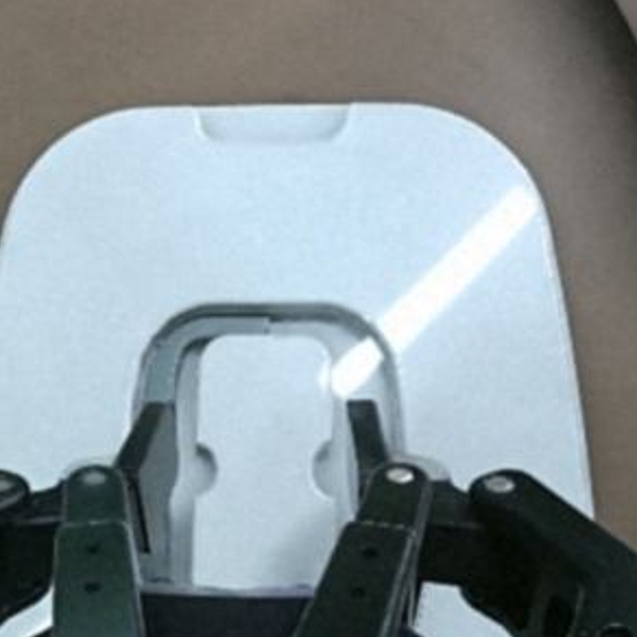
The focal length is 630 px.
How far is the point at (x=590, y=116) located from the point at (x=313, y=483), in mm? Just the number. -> 225
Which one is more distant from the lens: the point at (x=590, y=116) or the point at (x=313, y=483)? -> point at (x=590, y=116)
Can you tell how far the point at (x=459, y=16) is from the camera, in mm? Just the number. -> 314
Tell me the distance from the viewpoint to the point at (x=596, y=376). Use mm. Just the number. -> 241
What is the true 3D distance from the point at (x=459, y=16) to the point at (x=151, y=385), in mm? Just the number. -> 253
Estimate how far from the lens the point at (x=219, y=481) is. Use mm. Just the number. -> 210
